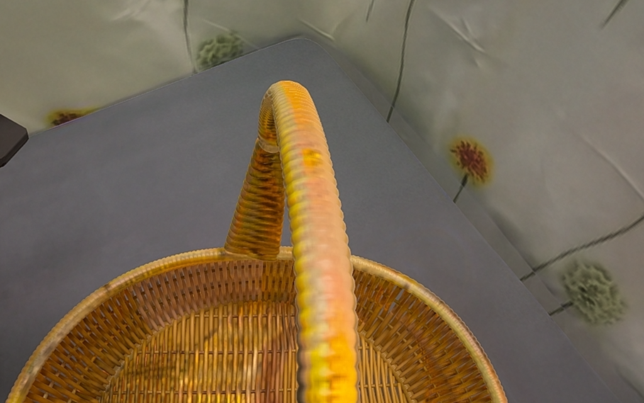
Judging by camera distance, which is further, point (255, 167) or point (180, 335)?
point (180, 335)

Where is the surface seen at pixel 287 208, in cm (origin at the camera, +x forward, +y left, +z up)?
(11.2, 0.7, -0.1)

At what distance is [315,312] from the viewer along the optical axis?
96 millimetres

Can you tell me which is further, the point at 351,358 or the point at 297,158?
the point at 297,158

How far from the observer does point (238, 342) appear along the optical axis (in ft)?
1.190

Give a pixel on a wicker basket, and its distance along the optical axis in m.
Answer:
(294, 150), 0.119 m

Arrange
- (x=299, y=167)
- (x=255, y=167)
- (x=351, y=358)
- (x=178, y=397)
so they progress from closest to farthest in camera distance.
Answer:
(x=351, y=358) < (x=299, y=167) < (x=255, y=167) < (x=178, y=397)

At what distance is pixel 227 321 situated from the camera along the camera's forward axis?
36.9 centimetres

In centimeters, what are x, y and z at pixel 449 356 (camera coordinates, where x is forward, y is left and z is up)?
(31.9, -7.7, -9.3)

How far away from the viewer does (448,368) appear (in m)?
0.322

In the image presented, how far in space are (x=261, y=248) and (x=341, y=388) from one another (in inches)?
8.71

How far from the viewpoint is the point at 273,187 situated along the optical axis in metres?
0.268

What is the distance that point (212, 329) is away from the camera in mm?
366

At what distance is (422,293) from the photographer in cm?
31.4

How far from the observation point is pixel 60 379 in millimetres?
297

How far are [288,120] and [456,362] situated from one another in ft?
0.776

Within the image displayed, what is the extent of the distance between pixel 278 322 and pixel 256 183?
14.3cm

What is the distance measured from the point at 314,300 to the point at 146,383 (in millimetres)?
287
